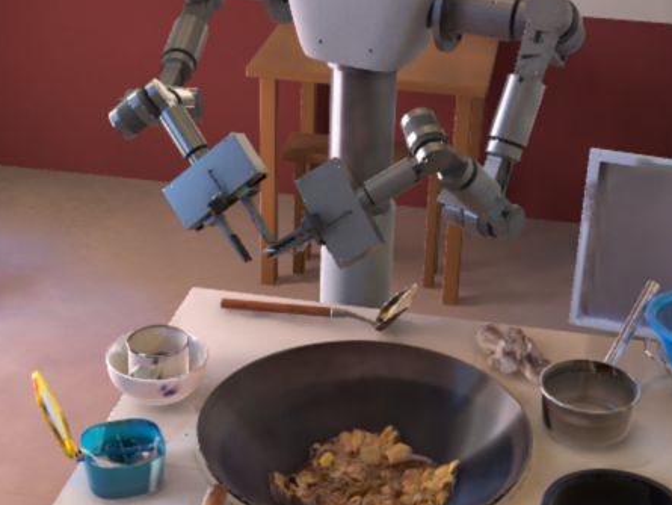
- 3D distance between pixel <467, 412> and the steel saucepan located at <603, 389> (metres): 0.26
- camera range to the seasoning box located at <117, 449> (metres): 2.08
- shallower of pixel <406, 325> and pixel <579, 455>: pixel <579, 455>
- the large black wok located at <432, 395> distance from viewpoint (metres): 2.43
